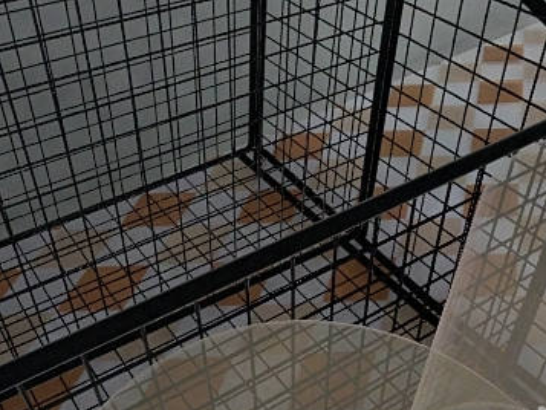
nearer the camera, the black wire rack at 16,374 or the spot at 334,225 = black wire rack at 16,374
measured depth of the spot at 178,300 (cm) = 12.0
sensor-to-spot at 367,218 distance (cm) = 14.4
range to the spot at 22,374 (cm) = 10.5
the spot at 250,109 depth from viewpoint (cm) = 36.8
